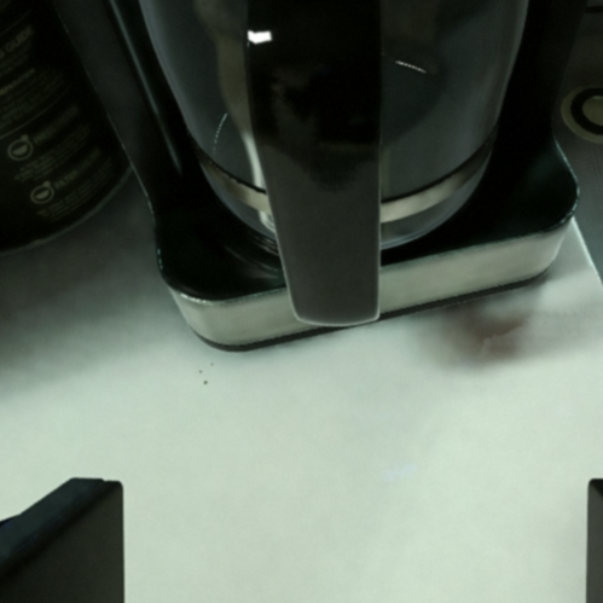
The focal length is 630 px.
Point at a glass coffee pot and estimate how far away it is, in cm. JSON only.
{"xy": [361, 48], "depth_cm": 13.5}
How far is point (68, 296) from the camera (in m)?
0.33
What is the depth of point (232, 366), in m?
0.31
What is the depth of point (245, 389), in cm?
30.4
